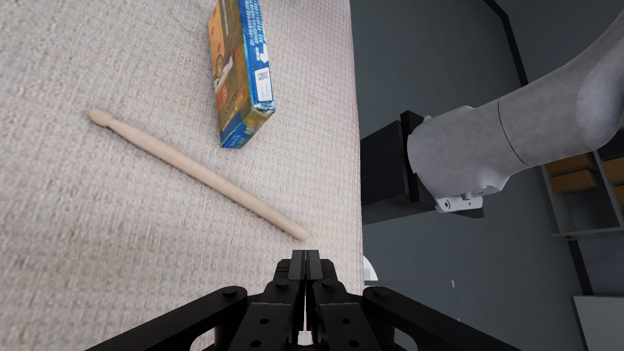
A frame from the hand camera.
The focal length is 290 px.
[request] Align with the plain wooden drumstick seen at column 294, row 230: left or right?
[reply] Left.
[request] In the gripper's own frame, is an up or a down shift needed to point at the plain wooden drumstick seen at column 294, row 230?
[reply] It's down in the gripper's frame.
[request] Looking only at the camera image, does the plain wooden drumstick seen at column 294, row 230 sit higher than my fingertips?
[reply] Yes.
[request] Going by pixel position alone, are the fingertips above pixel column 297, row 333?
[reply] Yes.
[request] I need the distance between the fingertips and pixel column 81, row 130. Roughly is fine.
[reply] Roughly 23 centimeters.
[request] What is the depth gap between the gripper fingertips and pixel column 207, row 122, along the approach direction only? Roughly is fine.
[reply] Around 18 centimeters forward.
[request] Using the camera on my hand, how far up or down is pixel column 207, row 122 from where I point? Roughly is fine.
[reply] 9 centimeters up in the tool frame.
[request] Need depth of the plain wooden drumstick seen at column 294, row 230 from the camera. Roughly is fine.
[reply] Roughly 32 centimeters from the viewpoint.
